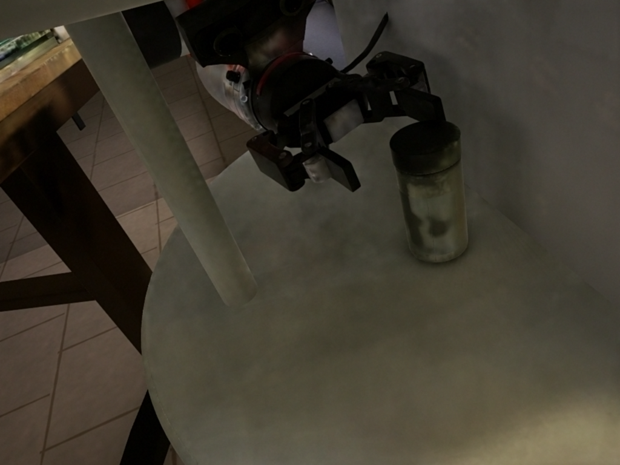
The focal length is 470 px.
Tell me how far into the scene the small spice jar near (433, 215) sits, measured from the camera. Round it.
I'd estimate 12 in.

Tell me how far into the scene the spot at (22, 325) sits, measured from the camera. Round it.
I'd estimate 57 in.

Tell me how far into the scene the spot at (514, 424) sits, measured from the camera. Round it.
I'd estimate 9 in.

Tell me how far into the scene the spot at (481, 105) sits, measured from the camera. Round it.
I'd estimate 13 in.

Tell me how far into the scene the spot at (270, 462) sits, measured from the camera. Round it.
I'd estimate 10 in.

